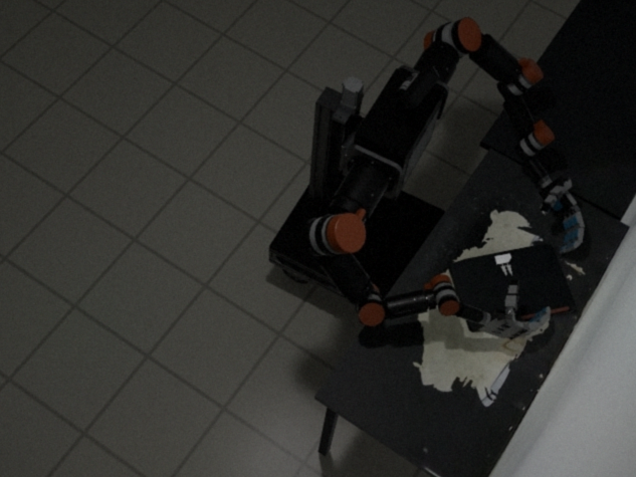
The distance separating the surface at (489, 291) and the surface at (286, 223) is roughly three feet.
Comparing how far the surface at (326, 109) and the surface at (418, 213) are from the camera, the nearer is the surface at (326, 109).
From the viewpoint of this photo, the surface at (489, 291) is ten feet away.
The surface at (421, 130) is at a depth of nine feet.
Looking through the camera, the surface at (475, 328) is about nine feet away.
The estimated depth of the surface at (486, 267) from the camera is ten feet.
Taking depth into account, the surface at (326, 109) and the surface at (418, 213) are three feet apart.
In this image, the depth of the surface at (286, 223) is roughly eleven feet.
